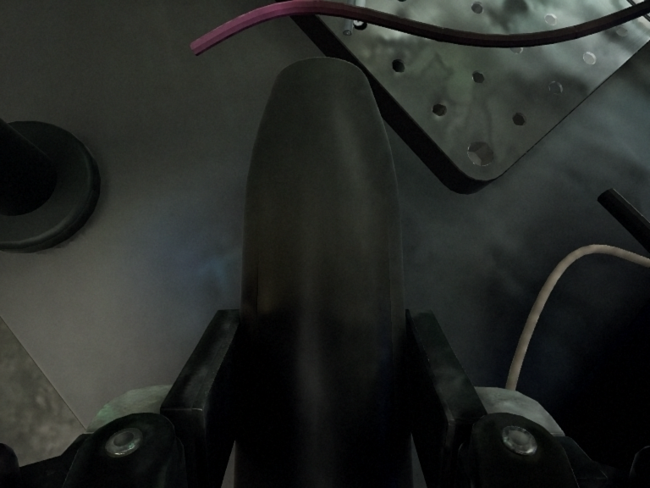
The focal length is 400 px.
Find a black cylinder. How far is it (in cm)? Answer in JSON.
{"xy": [348, 263], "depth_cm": 8.0}
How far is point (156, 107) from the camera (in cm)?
17.0
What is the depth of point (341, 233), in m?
0.08
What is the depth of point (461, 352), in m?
0.16
